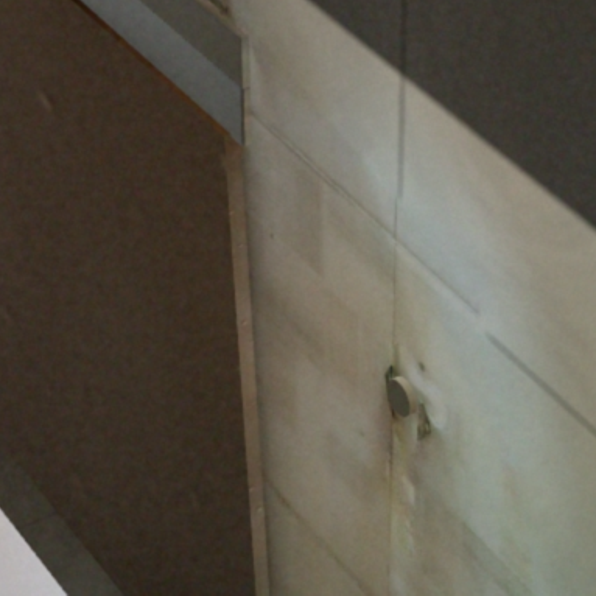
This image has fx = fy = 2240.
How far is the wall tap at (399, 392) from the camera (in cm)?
128.0
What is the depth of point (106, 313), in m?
1.692
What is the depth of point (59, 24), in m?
1.583
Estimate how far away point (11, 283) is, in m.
1.864
